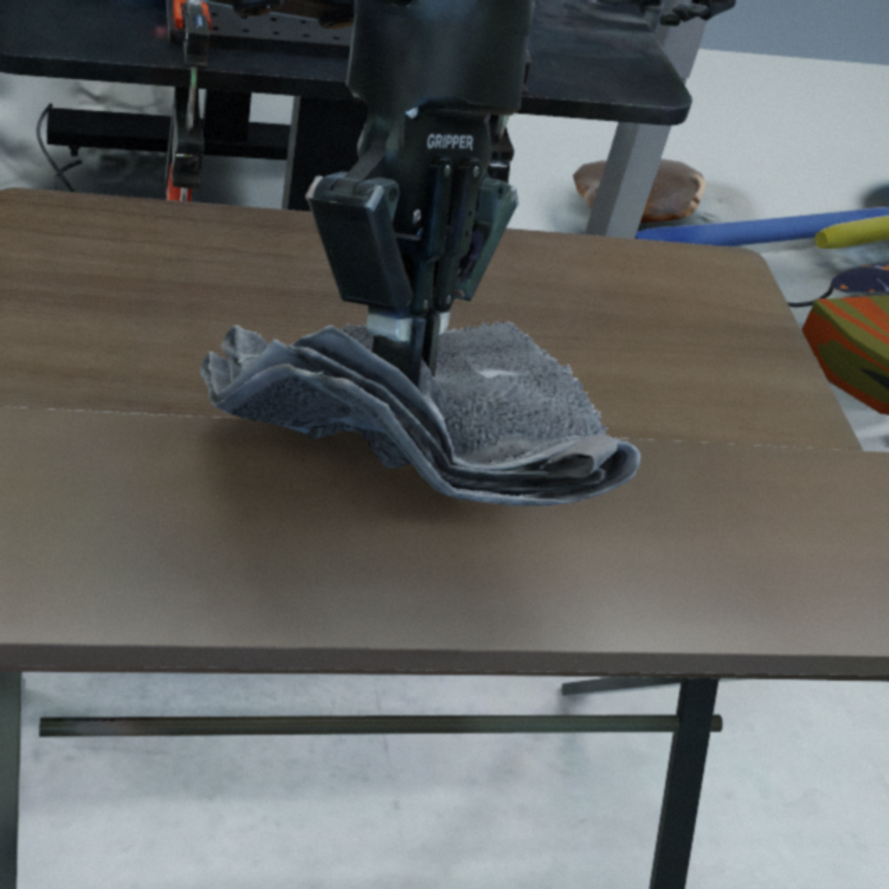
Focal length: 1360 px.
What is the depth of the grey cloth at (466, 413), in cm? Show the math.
True span ~ 16.8 cm
Opposite edges: (227, 413), (599, 413)
Span in the image = 599 - 227 = 372 px
Distance = focal length * true span / span in the image = 1360 * 16.8 / 372 = 61.4 cm
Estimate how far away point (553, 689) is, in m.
1.68
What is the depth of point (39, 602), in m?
0.59
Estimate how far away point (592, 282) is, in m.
1.09
